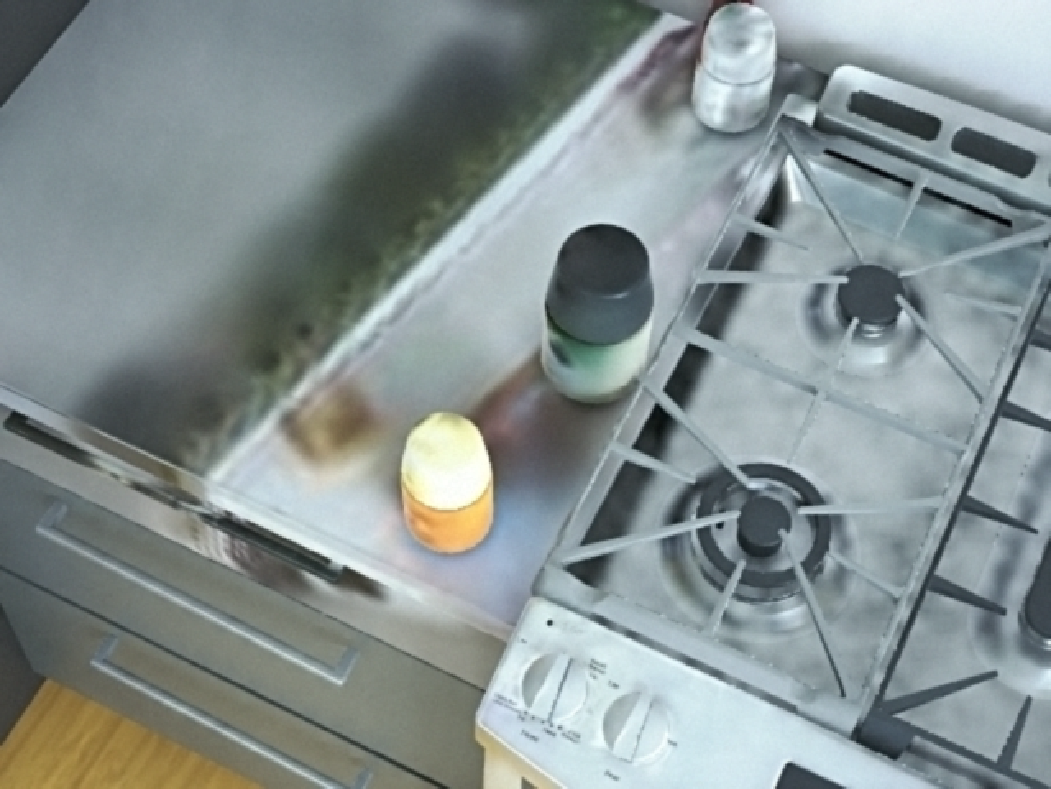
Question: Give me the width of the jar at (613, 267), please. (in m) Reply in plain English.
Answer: That'd be about 0.09 metres.

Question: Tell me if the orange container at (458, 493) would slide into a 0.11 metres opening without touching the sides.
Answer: Yes.

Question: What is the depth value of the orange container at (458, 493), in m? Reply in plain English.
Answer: It's 1.47 metres away.

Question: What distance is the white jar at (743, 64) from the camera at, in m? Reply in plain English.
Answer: Estimated at 1.70 metres.

